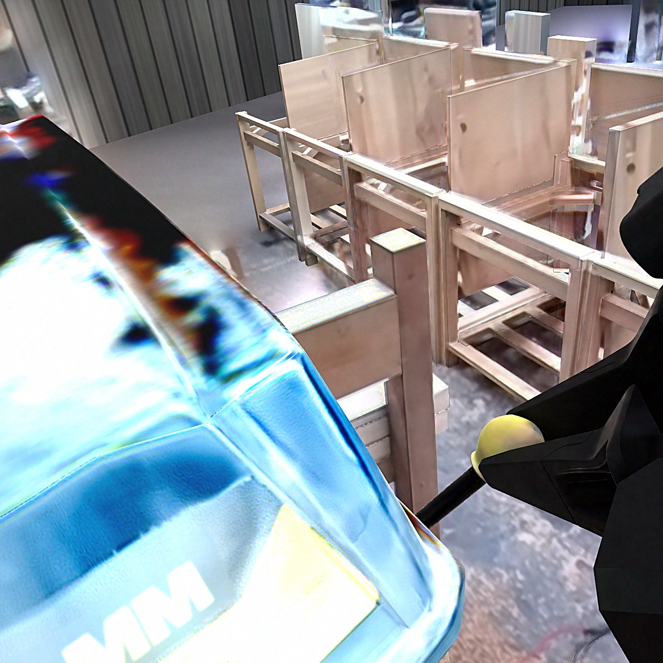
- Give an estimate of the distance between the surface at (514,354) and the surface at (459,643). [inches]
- 35.0 in
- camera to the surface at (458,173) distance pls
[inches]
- 58.9 in
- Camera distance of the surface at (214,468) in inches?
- 5.2 in
